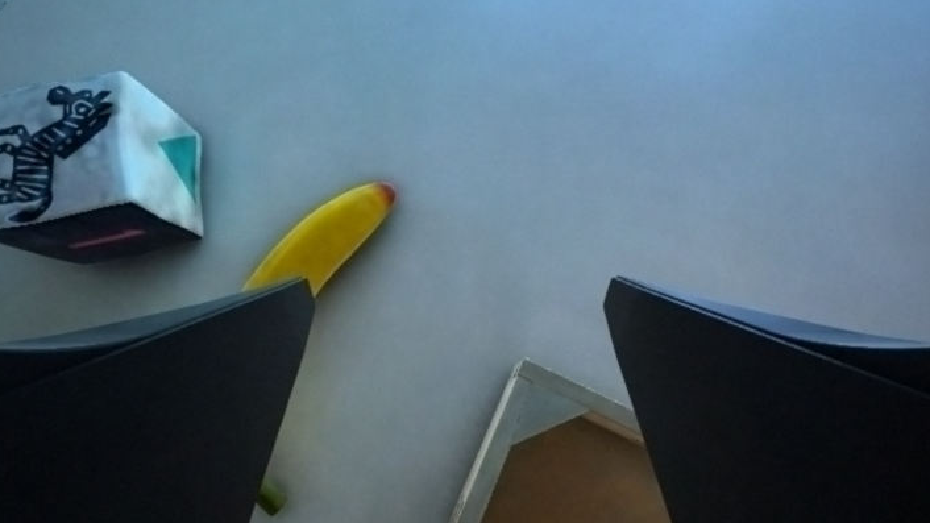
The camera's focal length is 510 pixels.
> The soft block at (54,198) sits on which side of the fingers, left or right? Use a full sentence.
The soft block at (54,198) is positioned to the gripper's left.
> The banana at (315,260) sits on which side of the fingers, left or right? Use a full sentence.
The banana at (315,260) is positioned to the gripper's left.
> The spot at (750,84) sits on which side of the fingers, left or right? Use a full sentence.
The spot at (750,84) is positioned to the gripper's right.
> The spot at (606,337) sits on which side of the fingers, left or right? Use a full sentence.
The spot at (606,337) is positioned to the gripper's right.
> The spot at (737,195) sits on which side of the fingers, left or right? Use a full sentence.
The spot at (737,195) is positioned to the gripper's right.
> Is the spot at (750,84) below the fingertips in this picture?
No.
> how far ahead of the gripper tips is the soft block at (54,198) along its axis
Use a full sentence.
The soft block at (54,198) lies ahead of the gripper tips, along the gripper axis, by 105 millimetres.
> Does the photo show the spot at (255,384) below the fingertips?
Yes.
